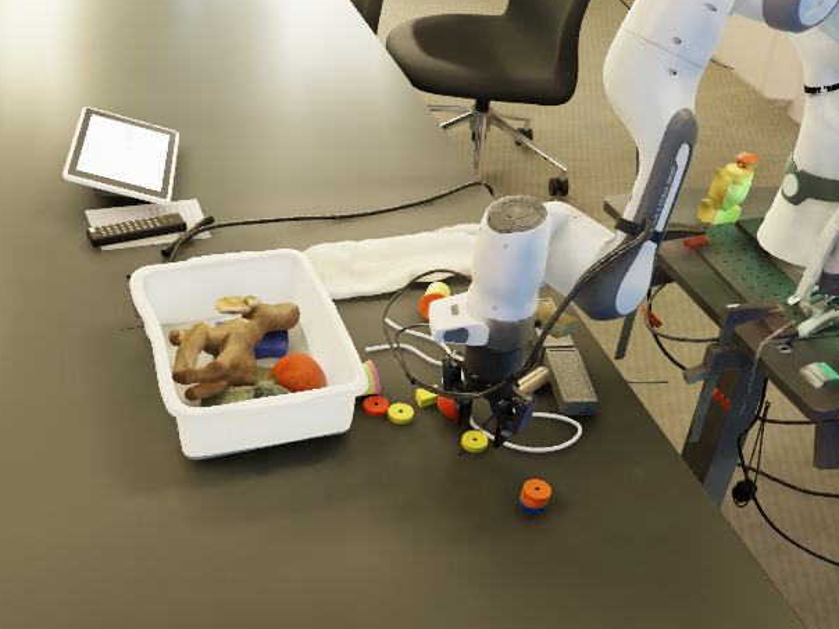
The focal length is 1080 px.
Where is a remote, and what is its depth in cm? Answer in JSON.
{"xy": [172, 221], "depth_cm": 184.7}
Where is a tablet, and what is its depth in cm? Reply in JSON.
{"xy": [110, 147], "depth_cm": 194.2}
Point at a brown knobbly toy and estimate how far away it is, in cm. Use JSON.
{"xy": [216, 378], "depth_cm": 147.2}
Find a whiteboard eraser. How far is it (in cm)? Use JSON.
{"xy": [564, 378], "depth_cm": 157.1}
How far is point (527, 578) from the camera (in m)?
1.304
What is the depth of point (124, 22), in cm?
257.2
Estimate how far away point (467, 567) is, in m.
1.312
